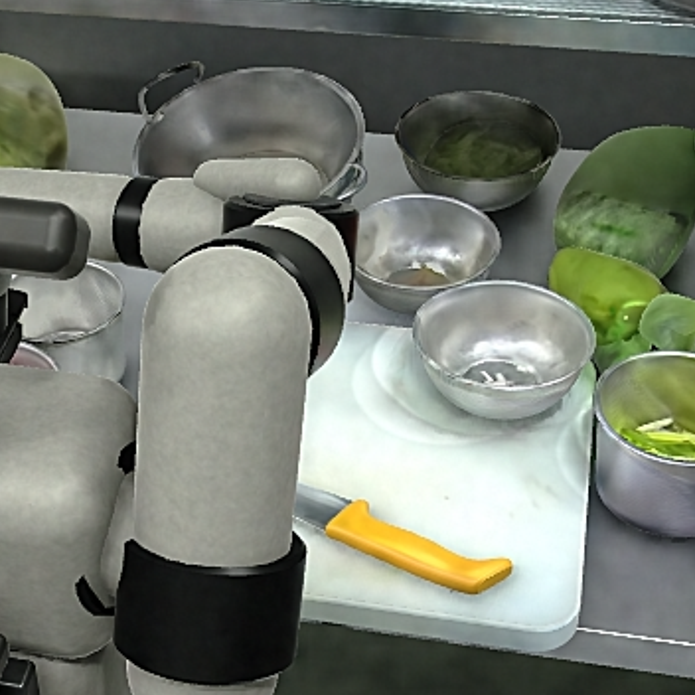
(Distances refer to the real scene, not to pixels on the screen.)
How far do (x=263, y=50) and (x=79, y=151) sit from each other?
2.897ft

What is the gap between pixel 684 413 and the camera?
4.787ft

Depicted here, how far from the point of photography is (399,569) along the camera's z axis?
1321 millimetres

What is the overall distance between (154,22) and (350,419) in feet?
4.517

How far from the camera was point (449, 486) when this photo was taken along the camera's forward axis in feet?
4.569

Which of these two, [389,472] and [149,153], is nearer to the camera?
[389,472]

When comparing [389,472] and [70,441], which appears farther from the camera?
[389,472]

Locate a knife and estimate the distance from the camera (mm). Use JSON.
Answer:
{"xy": [427, 555], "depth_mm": 1307}

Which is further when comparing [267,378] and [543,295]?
[543,295]

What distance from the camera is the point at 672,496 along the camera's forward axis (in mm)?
1355

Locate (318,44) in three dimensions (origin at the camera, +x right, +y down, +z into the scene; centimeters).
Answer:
(-4.6, -48.7, 263.6)

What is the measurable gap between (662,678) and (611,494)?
0.715m

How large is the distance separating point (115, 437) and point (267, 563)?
106 mm

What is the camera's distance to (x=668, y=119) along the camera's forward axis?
2.630m

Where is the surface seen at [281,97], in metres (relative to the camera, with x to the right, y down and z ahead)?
(-0.070, -0.265, 1.736)

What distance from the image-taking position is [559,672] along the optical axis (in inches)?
80.34

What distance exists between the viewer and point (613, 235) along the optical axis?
162.9cm

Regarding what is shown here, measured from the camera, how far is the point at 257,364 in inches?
30.35
